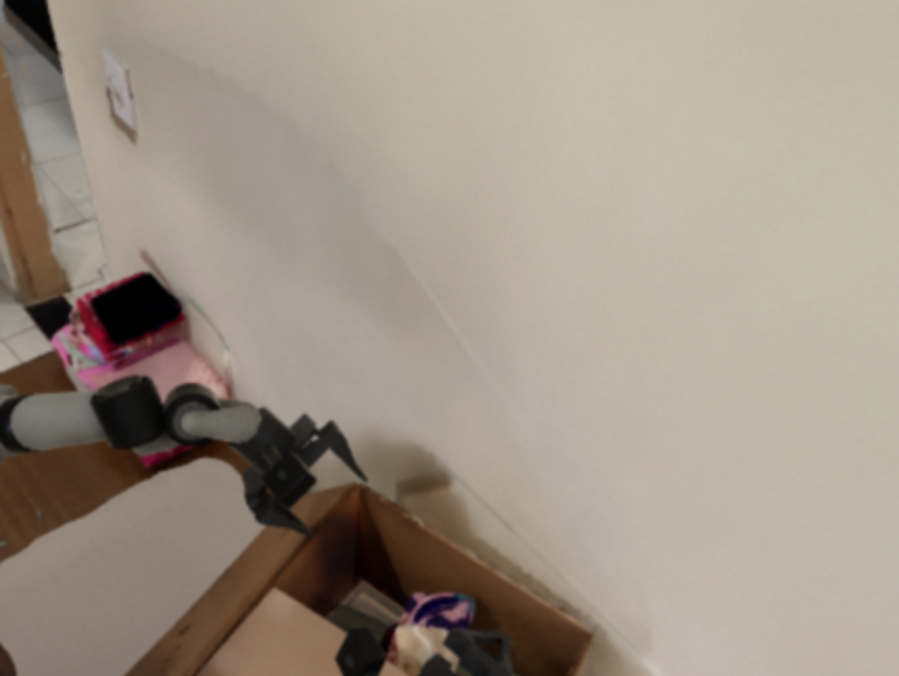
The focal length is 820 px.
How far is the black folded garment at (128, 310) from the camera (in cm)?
142.4
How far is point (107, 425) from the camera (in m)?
0.82
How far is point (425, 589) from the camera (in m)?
1.09
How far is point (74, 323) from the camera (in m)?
1.49
